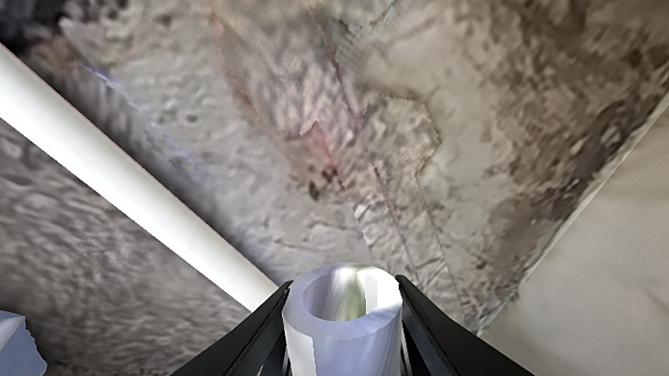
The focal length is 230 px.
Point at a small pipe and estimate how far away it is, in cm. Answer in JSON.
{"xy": [363, 357], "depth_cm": 6.8}
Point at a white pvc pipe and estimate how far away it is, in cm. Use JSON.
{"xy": [142, 196], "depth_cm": 15.5}
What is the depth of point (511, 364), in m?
0.047
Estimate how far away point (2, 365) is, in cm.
18.0
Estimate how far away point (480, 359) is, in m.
0.049
